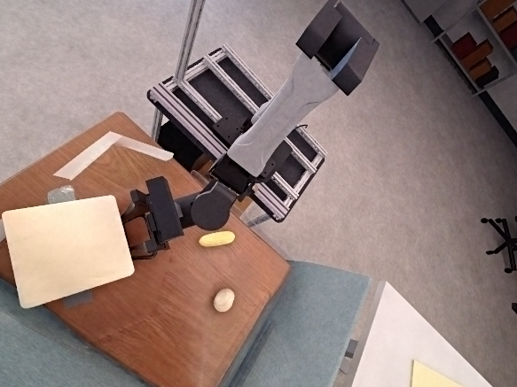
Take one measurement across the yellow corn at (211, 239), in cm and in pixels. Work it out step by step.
True size ≈ 8.7 cm
Edge pixels: (199, 241), (234, 236)
Size in the image = √((234 − 199)² + (241 − 236)²) = 35 px
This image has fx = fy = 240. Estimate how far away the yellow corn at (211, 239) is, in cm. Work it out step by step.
Depth = focal length × true size ÷ size in the image = 240 × 8.7 ÷ 35 = 59.7 cm
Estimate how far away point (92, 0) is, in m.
1.34
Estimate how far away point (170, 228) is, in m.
0.34
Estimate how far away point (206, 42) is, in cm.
161.7
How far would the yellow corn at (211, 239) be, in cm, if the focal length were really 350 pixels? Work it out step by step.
Depth = focal length × true size ÷ size in the image = 350 × 8.7 ÷ 35 = 87.0 cm
